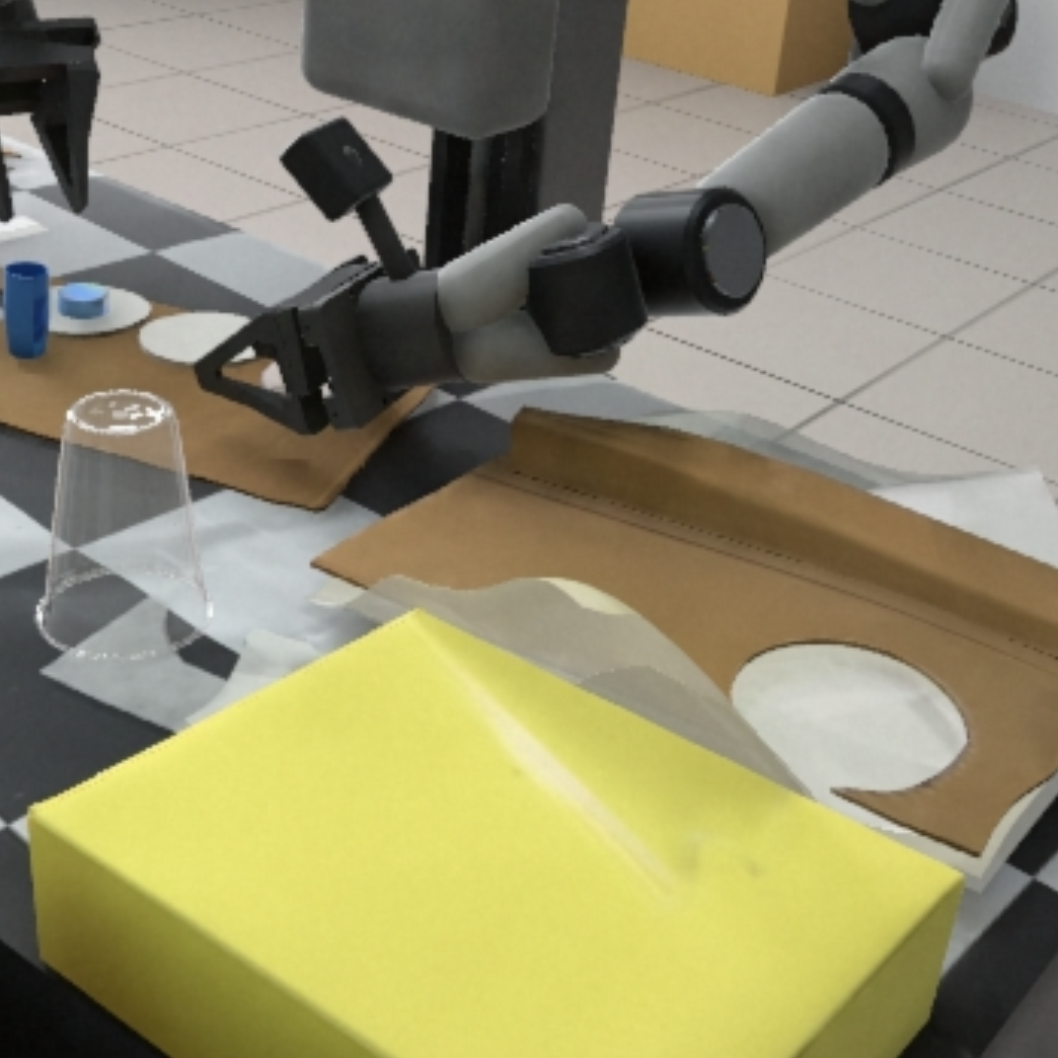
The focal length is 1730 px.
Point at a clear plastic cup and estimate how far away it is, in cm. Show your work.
Pixel: (126, 515)
Opposite edges: (117, 662), (155, 395)
Size in pixels = √((155 - 117)² + (662 - 395)²) = 270 px
Actual size ≈ 11.1 cm
Depth = focal length × actual size / size in pixels = 1730 × 11.1 / 270 = 71.1 cm
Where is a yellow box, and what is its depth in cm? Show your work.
Pixel: (472, 922)
Opposite edges: (30, 860), (933, 860)
Size in pixels = 933 - 30 = 903 px
Actual size ≈ 28.9 cm
Depth = focal length × actual size / size in pixels = 1730 × 28.9 / 903 = 55.4 cm
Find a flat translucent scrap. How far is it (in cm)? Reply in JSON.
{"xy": [171, 700], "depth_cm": 69.2}
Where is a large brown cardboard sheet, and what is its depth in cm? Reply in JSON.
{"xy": [764, 560], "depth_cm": 80.1}
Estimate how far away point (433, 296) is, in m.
0.831
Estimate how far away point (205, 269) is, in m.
1.111
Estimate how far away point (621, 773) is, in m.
0.595
